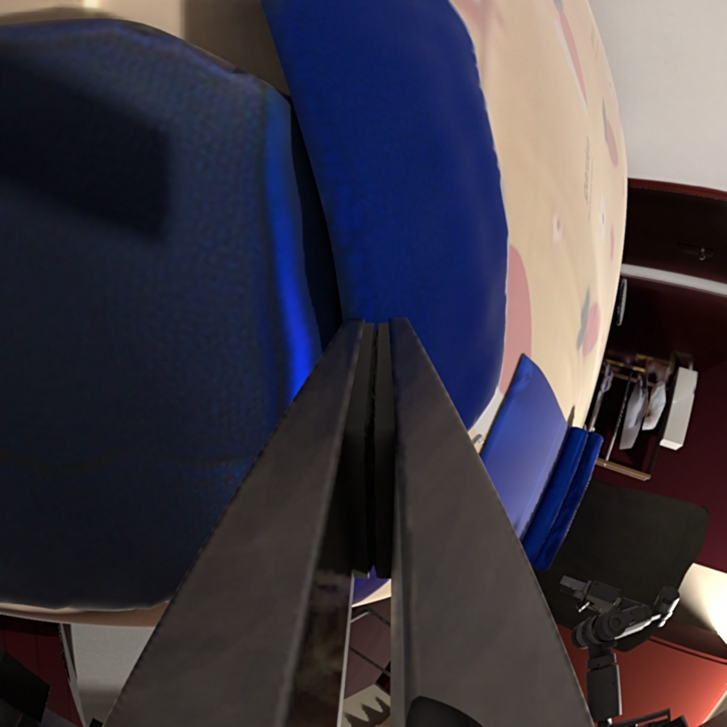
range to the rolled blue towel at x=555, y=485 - 64 cm.
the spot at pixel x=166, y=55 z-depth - 6 cm.
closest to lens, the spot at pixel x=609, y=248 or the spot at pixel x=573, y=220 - The spot at pixel x=573, y=220.
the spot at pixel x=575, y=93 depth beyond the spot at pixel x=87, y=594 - 31 cm.
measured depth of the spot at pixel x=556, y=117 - 32 cm.
